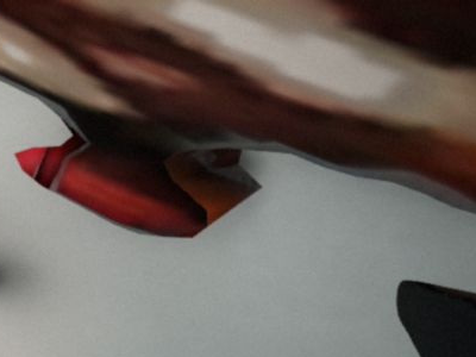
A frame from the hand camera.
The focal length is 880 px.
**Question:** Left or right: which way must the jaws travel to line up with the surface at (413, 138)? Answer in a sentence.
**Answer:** With the gripper as reference, the surface at (413, 138) sits to the right.

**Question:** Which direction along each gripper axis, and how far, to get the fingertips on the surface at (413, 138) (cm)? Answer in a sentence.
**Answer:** The hand-frame displacement from the fingertips to the surface at (413, 138) is 7.1 cm right, 2.1 cm up and 5.6 cm forward.

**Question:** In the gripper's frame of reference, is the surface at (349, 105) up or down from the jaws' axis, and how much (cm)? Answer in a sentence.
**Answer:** In gripper coordinates, the vertical correction needed to align with the surface at (349, 105) is 3.1 cm up.

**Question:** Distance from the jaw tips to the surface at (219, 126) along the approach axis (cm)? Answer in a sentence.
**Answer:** Measured along the approach axis, the fingertips are short of the surface at (219, 126) by 6.1 cm.

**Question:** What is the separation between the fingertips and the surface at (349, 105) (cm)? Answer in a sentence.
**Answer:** The surface at (349, 105) sits 7.8 cm from the gripper's fingertips.

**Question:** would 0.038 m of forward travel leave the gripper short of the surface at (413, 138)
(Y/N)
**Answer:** Y

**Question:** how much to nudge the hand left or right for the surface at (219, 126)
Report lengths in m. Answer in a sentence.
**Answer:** The left/right gap between the gripper fingers and the surface at (219, 126) measures 0.021 m right.

